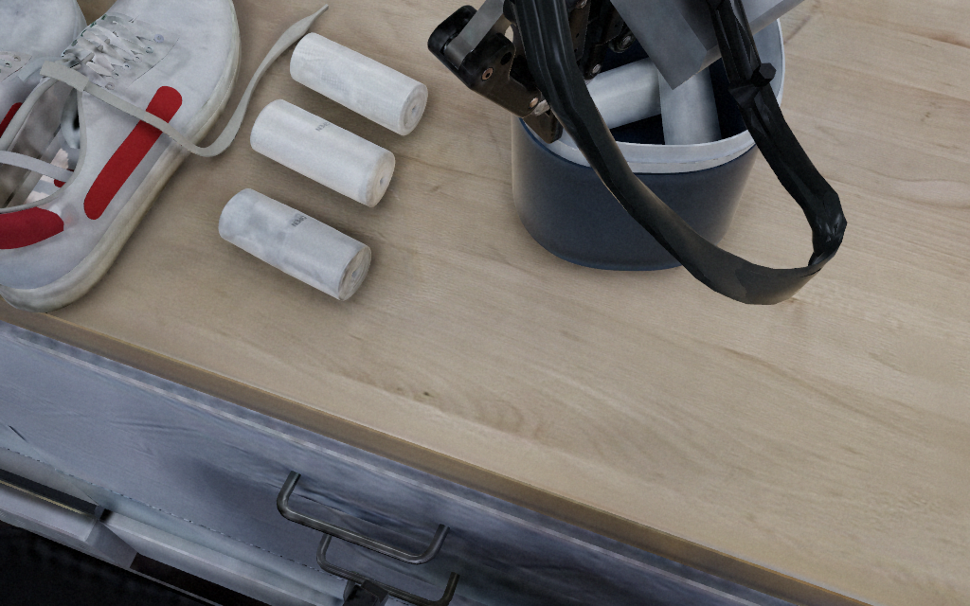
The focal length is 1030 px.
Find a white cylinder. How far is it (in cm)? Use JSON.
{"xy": [332, 156], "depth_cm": 57.4}
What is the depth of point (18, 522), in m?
1.219
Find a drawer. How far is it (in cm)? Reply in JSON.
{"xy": [247, 583], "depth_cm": 114.3}
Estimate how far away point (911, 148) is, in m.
0.610
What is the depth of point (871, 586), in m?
0.493
